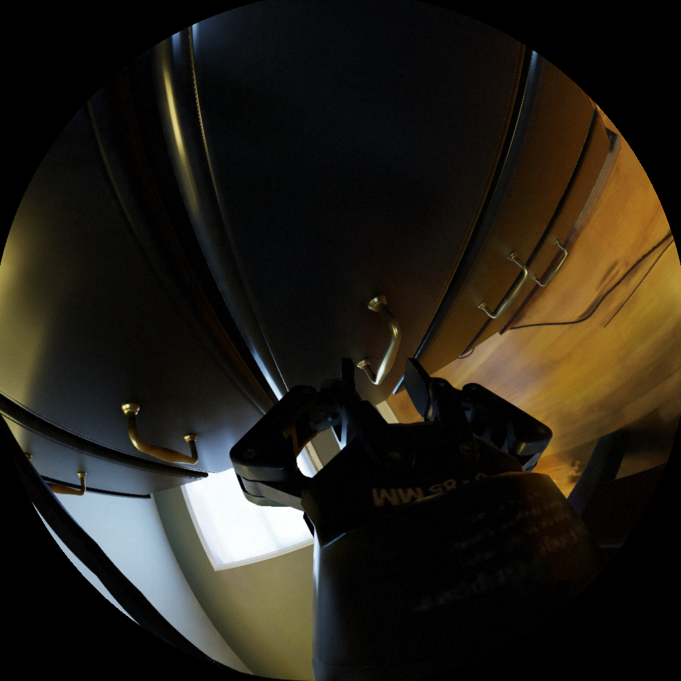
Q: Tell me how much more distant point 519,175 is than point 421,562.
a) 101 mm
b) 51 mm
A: a
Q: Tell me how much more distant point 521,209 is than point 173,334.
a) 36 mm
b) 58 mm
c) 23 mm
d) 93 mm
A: b
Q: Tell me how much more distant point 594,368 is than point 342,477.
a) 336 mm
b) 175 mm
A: a
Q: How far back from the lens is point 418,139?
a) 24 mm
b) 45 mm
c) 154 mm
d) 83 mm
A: d
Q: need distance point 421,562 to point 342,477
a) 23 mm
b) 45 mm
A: b
